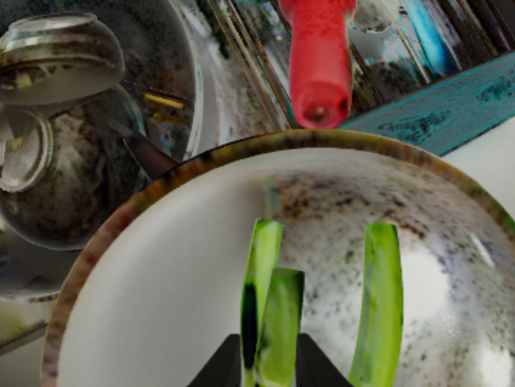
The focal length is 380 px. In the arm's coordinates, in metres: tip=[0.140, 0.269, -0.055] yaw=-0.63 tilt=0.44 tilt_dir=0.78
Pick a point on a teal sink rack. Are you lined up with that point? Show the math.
Teal sink rack: pixel (455, 112)
Going straight down, the gripper lands at: (264, 333)
Gap right in the picture ≈ 0.096 m
Gap up in the picture ≈ 0.090 m
Picture right, in the arm's axes = (cos(yaw), sin(yaw)) = (cos(-0.63), sin(-0.63)) = (0.808, -0.589)
Picture up, in the arm's axes = (-sin(yaw), cos(yaw)) = (0.589, 0.808)
Move = gap right × picture right + gap up × picture up = 0.096 × (0.808, -0.589) + 0.090 × (0.589, 0.808) = (0.131, 0.016) m
New position = tip + move = (0.140, 0.269) + (0.131, 0.016) = (0.271, 0.285) m
Distance to move = √(0.131² + 0.016²) = 0.132 m
Lined up (within 0.02 m)? 0.132 ≥ 0.02, so no
